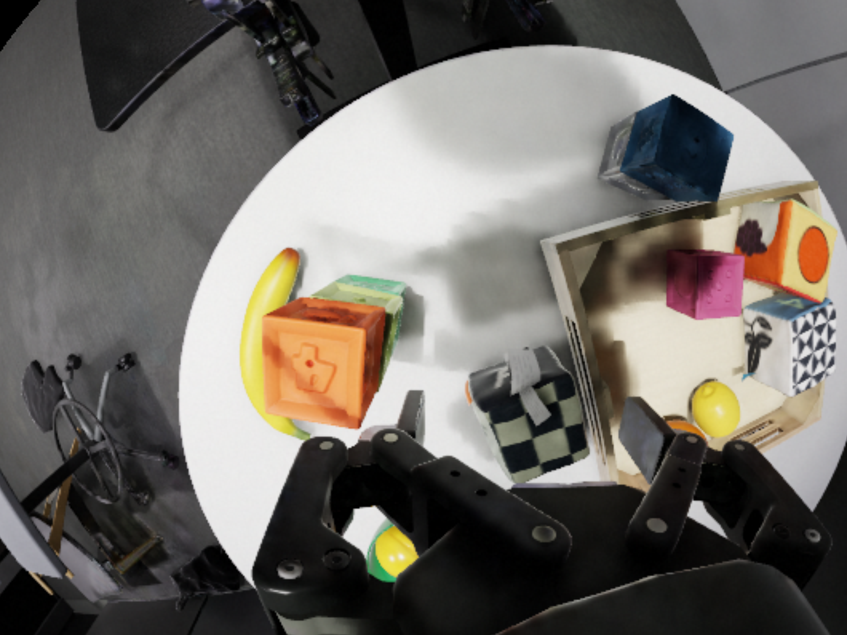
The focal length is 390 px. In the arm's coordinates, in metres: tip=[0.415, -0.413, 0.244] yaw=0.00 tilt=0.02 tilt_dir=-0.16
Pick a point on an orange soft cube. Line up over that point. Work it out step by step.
Orange soft cube: pixel (336, 351)
Spot straight below the gripper: (489, 314)
Gap right in the picture ~ -0.088 m
Gap up in the picture ~ 0.015 m (measured in the arm's xy plane; from this camera angle, the point appears below the landing spot)
Picture right, in the arm's axes = (cos(yaw), sin(yaw)) = (cos(0.00), sin(0.00)) = (1.000, 0.000)
Picture up, in the arm's axes = (-sin(yaw), cos(yaw)) = (0.000, 1.000)
Move = gap right * picture right + gap up * picture up = -0.088 * (1.000, 0.000) + 0.015 * (0.000, 1.000) = (-0.088, 0.015) m
New position = tip + move = (0.415, -0.413) + (-0.088, 0.015) = (0.327, -0.398) m
Length of the move = sqrt((-0.088)**2 + 0.015**2) = 0.089 m
Lined up to begin with (within 0.02 m)? 0.089 >= 0.02, so no
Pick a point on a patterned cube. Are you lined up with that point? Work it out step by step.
Patterned cube: pixel (803, 347)
Spot straight below the gripper: (489, 314)
Gap right in the picture ~ 0.291 m
Gap up in the picture ~ 0.014 m (measured in the arm's xy plane; from this camera angle, the point appears below the landing spot)
Picture right, in the arm's axes = (cos(yaw), sin(yaw)) = (cos(0.00), sin(0.00)) = (1.000, 0.000)
Picture up, in the arm's axes = (-sin(yaw), cos(yaw)) = (0.000, 1.000)
Move = gap right * picture right + gap up * picture up = 0.291 * (1.000, 0.000) + 0.014 * (0.000, 1.000) = (0.291, 0.014) m
New position = tip + move = (0.415, -0.413) + (0.291, 0.014) = (0.706, -0.399) m
Length of the move = sqrt(0.291**2 + 0.014**2) = 0.291 m
Lined up (within 0.02 m)? 0.291 >= 0.02, so no
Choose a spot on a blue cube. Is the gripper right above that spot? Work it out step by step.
Blue cube: pixel (673, 159)
Spot straight below the gripper: (489, 314)
Gap right in the picture ~ 0.101 m
Gap up in the picture ~ 0.134 m
Picture right, in the arm's axes = (cos(yaw), sin(yaw)) = (cos(0.00), sin(0.00)) = (1.000, 0.000)
Picture up, in the arm's axes = (-sin(yaw), cos(yaw)) = (0.000, 1.000)
Move = gap right * picture right + gap up * picture up = 0.101 * (1.000, 0.000) + 0.134 * (0.000, 1.000) = (0.101, 0.134) m
New position = tip + move = (0.415, -0.413) + (0.101, 0.134) = (0.516, -0.279) m
Length of the move = sqrt(0.101**2 + 0.134**2) = 0.168 m
Lined up (within 0.02 m)? 0.168 >= 0.02, so no
